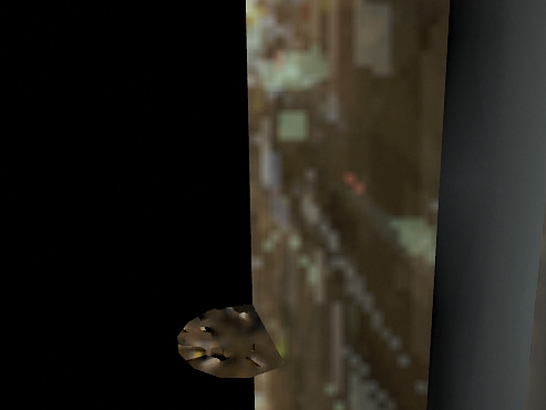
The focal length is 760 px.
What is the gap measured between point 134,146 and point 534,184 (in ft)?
3.50

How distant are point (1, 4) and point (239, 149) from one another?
0.62 m

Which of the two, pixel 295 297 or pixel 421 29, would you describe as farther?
pixel 295 297

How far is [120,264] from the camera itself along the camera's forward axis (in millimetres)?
1843

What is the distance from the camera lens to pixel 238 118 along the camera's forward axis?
181.0 cm

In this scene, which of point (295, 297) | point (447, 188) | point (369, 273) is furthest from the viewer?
point (295, 297)

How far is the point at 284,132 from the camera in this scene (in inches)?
59.62

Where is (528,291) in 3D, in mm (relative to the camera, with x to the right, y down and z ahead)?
(317, 108, 957)

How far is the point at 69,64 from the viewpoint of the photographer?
167.0 centimetres

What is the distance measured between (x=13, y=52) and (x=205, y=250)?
647mm

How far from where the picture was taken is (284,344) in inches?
66.08

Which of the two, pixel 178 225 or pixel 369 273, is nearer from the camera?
pixel 369 273

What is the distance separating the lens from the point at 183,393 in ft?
6.56

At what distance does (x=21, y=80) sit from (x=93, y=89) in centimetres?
15.5

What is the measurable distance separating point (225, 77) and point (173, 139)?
0.621 feet

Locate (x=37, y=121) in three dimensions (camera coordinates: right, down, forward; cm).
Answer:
(-52.7, -18.7, 168.9)

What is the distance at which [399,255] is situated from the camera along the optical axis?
101.1 cm

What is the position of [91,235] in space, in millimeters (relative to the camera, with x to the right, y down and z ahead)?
(-431, 72, 1802)

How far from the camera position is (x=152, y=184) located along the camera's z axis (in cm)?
180.4

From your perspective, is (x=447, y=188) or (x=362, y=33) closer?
(x=447, y=188)

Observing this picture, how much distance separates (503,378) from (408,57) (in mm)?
427

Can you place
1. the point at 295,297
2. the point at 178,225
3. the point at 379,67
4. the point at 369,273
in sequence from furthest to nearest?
the point at 178,225, the point at 295,297, the point at 369,273, the point at 379,67

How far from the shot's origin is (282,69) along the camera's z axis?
147.9 cm
